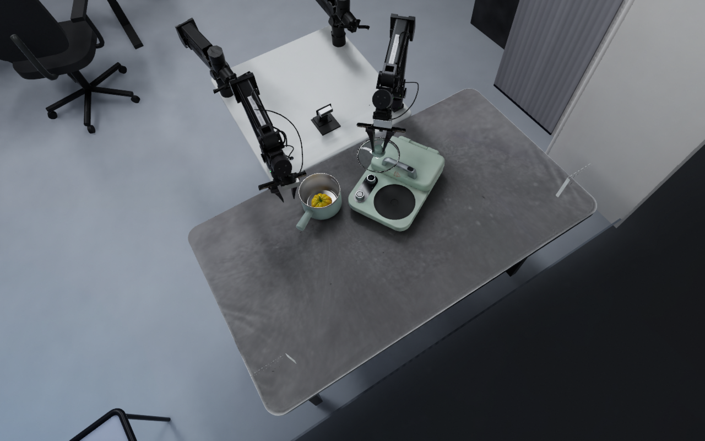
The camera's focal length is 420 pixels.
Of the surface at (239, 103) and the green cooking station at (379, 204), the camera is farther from the surface at (239, 103).
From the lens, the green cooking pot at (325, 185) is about 168 cm away.
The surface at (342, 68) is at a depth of 200 cm.
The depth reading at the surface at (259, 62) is 204 cm.
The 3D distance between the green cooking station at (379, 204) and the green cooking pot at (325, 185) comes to 24 cm.
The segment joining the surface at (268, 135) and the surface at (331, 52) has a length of 92 cm.
